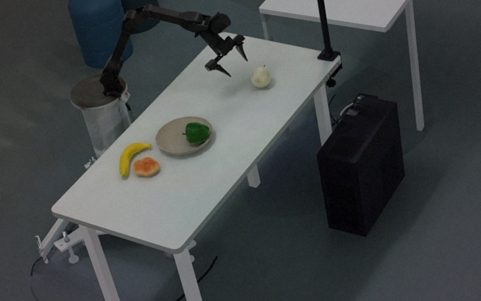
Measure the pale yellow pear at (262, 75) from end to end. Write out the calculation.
Actual span ≈ 7.9 cm
Edge pixels: (251, 81), (269, 72)
Apparent span = √((269 - 251)² + (81 - 72)²) = 20 px
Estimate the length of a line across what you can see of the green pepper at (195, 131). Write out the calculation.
Actual span ≈ 7.8 cm
Edge pixels: (195, 122), (195, 142)
Apparent span = 142 - 122 = 20 px
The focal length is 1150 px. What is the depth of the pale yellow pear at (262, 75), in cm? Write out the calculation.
Depth = focal length × actual span / apparent span = 1150 × 7.9 / 20 = 454.2 cm
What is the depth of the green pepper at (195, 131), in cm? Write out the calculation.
Depth = focal length × actual span / apparent span = 1150 × 7.8 / 20 = 448.5 cm
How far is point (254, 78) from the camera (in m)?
4.498
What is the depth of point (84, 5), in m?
6.016
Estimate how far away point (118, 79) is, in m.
4.673
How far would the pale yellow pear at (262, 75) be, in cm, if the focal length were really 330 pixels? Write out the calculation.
Depth = focal length × actual span / apparent span = 330 × 7.9 / 20 = 130.3 cm
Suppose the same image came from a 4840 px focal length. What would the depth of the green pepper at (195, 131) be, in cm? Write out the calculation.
Depth = focal length × actual span / apparent span = 4840 × 7.8 / 20 = 1887.6 cm
